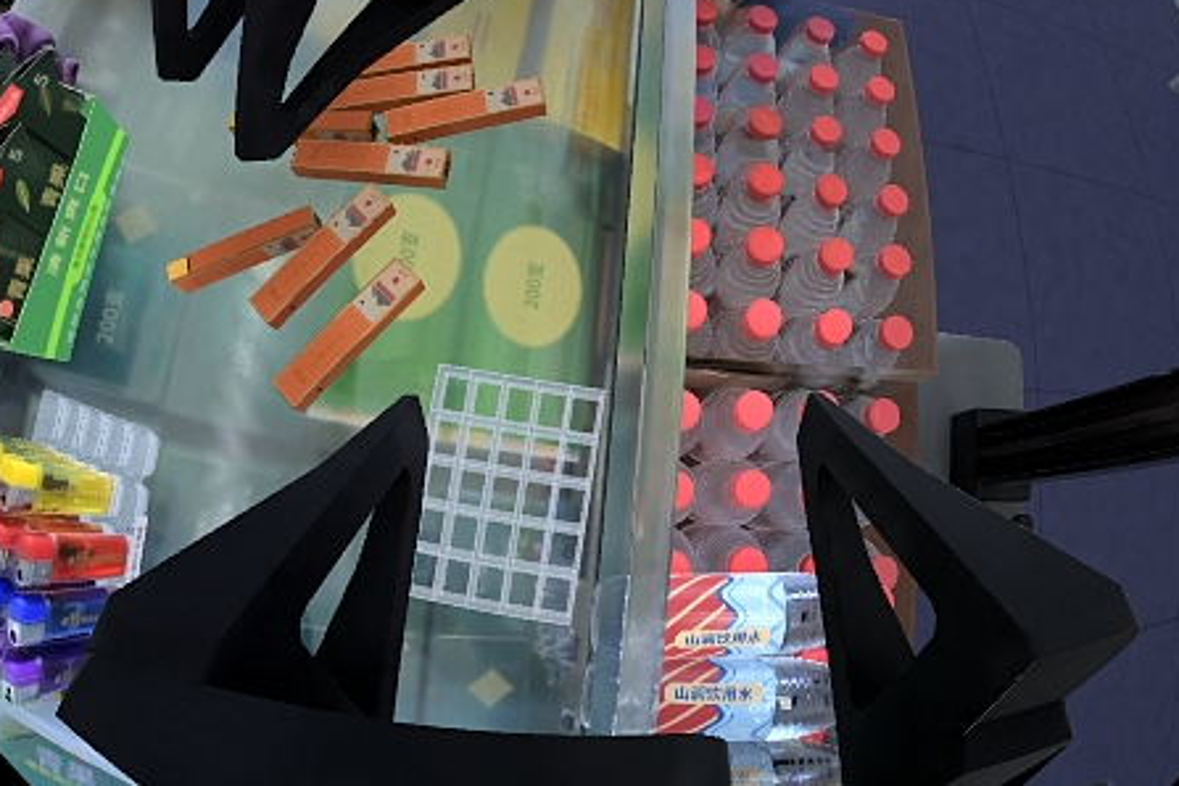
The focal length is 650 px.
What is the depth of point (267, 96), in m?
0.133
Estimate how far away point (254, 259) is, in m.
0.282
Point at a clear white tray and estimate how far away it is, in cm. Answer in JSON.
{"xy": [531, 431], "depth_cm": 26.5}
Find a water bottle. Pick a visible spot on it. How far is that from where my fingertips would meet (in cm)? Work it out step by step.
Where the fingertips would meet: pixel (614, 418), depth ≈ 12.9 cm
Water bottle: pixel (734, 491), depth ≈ 48.7 cm
Ahead = object depth − fingertip depth = 48.7 − 12.9 = 35.8 cm
Right of the fingertips ≈ 10.2 cm
Down from the fingertips ≈ 12.6 cm
Total distance = √(ahead² + right² + down²) = √(35.8² + 10.2² + 12.6²) = 39.3 cm
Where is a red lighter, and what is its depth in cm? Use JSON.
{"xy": [88, 557], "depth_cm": 20.4}
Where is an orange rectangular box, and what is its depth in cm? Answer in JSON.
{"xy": [317, 373], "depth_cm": 26.3}
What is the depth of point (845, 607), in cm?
10.3
